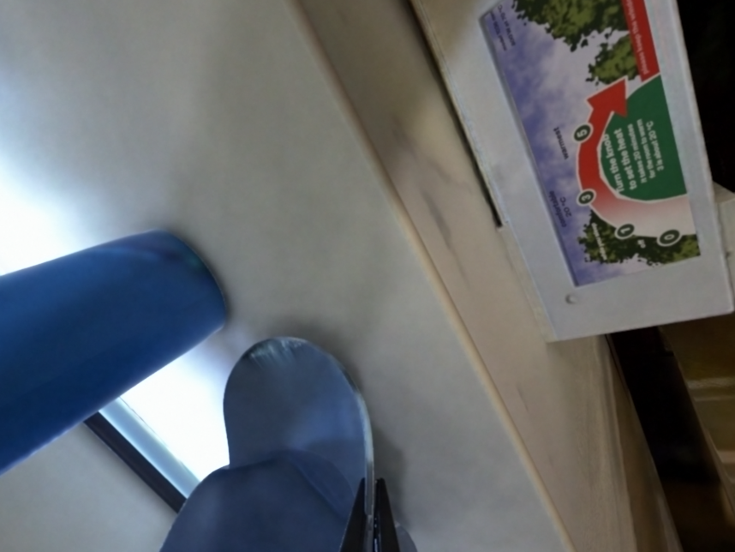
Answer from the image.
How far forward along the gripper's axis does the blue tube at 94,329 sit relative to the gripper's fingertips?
0.046 m
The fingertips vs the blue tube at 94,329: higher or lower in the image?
lower
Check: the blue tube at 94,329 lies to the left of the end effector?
yes
